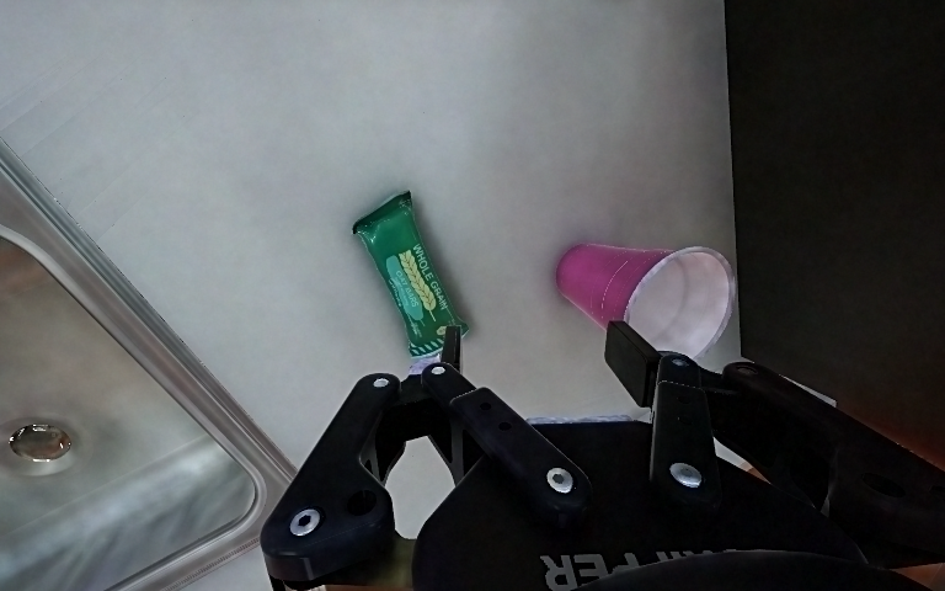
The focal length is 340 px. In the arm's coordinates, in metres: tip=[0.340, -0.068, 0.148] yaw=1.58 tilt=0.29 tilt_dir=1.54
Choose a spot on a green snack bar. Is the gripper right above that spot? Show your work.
Green snack bar: at (394, 257)
Going straight down, the gripper lands at: (455, 265)
Gap right in the image: about -0.053 m
Gap up in the image: about 0.016 m
Image right, in the arm's axes = (cos(yaw), sin(yaw)) = (cos(1.58), sin(1.58)) = (-0.009, 1.000)
Image up, in the arm's axes = (-sin(yaw), cos(yaw)) = (-1.000, -0.009)
Move = gap right * image right + gap up * image up = -0.053 * (-0.009, 1.000) + 0.016 * (-1.000, -0.009) = (-0.016, -0.053) m
Target = tip + move = (0.340, -0.068) + (-0.016, -0.053) = (0.324, -0.121) m
Distance to move = sqrt((-0.016)^2 + (-0.053)^2) = 0.055 m
Lined up (within 0.02 m)? 0.055 >= 0.02, so no
